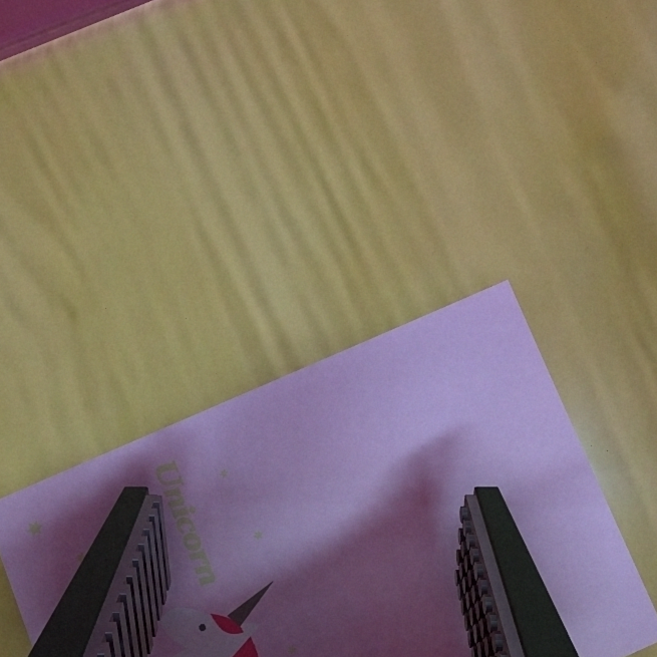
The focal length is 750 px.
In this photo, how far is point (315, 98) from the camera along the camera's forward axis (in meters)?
0.192

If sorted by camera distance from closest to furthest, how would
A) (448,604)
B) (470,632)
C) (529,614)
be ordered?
(529,614), (470,632), (448,604)

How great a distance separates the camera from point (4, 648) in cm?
18.1

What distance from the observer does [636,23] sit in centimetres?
19.4

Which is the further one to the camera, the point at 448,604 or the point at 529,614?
the point at 448,604

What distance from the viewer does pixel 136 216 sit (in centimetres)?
19.0

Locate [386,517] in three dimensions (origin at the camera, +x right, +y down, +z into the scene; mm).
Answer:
(14, 46, 182)

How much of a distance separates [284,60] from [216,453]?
10.1 centimetres

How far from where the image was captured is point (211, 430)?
184 millimetres

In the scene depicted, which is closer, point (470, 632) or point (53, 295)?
point (470, 632)

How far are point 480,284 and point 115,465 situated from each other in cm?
10.1

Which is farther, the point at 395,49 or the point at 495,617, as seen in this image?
the point at 395,49

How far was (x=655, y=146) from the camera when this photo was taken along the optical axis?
0.627 ft

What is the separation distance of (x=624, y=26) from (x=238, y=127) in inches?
4.02

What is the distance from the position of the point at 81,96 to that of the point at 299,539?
124 mm

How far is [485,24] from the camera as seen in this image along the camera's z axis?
0.194 meters

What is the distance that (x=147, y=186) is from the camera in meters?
0.190

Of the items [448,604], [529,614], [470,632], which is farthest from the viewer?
[448,604]

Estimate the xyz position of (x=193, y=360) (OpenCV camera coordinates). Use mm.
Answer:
(-34, 8, 187)

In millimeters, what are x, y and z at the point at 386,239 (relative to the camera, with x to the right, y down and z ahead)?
(15, -22, 189)

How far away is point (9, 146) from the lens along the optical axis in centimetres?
19.1

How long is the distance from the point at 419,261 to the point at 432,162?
25mm

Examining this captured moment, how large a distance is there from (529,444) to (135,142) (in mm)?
124
